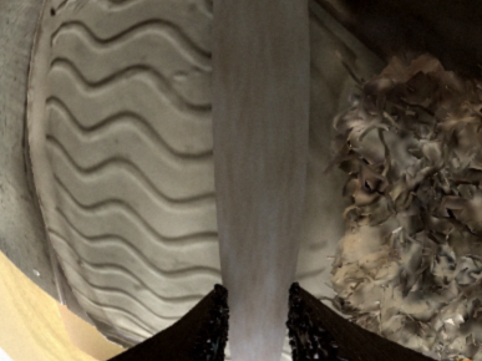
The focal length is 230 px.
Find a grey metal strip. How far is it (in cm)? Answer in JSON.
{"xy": [263, 47], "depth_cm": 5.0}
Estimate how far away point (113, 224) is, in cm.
9.3
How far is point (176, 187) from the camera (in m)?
0.08
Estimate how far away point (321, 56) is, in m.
0.06
